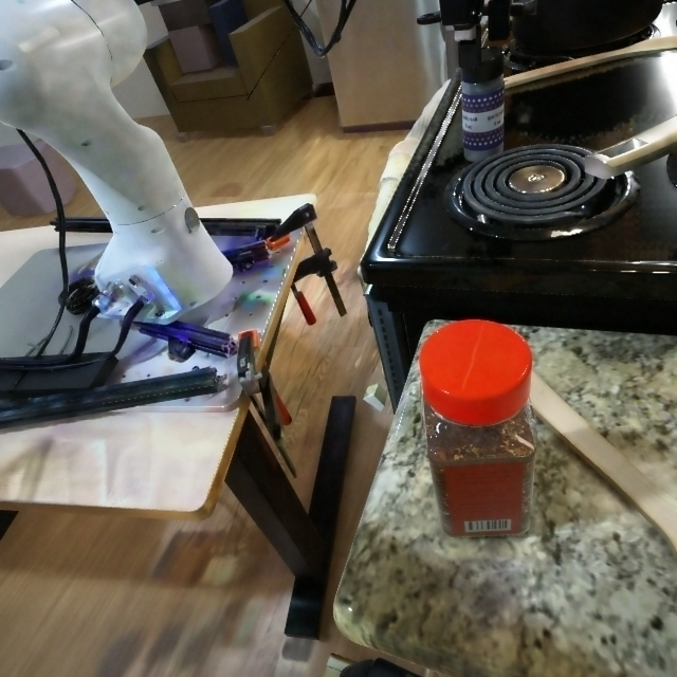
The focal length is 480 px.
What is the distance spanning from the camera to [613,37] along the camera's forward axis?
68.5cm

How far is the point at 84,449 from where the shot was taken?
2.038 feet

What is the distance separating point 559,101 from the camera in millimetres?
639

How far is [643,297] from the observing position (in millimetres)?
388

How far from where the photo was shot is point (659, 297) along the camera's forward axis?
0.383 metres

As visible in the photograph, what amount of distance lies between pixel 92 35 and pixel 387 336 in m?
0.445

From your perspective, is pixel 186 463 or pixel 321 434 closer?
pixel 186 463

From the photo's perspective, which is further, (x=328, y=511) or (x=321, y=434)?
(x=321, y=434)

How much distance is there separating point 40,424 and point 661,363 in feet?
2.429

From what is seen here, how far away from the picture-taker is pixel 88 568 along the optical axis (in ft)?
4.321

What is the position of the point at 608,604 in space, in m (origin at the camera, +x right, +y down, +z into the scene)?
(0.158, 0.155, 0.280)

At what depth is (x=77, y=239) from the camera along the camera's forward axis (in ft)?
3.542

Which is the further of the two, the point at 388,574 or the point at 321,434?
the point at 321,434

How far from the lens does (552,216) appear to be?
446mm

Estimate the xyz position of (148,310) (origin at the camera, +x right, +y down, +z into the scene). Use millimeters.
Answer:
(-281, -42, 711)

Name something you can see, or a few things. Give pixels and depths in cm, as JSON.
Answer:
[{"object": "spice bottle", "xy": [478, 102], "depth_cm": 51.9}]

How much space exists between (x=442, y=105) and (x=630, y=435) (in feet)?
1.773

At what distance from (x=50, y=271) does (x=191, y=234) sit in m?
0.477
